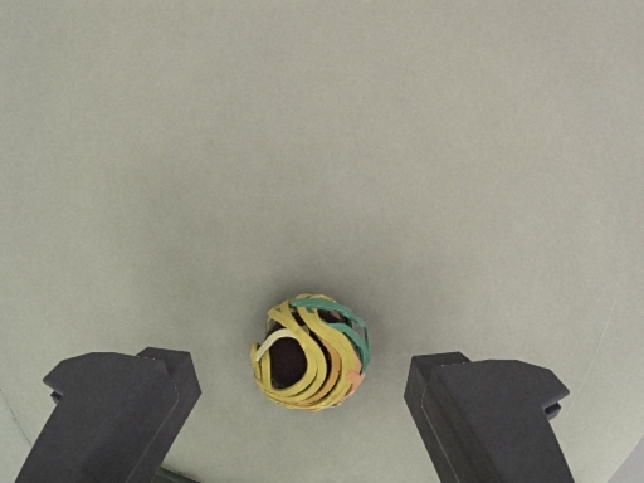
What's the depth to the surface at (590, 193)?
Approximately 8.4cm.
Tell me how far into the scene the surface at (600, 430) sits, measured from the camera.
I'd say 11.3cm.
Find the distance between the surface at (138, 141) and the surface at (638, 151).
About 20.1cm, straight-line.
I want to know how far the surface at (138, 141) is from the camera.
Its depth is about 9.0cm.
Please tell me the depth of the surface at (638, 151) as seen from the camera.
It's 7.8cm away.
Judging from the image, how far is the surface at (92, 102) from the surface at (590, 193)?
That's roughly 19.5cm.
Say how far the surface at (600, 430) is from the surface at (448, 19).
Around 24.4cm.
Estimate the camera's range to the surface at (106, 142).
About 9.1cm from the camera.
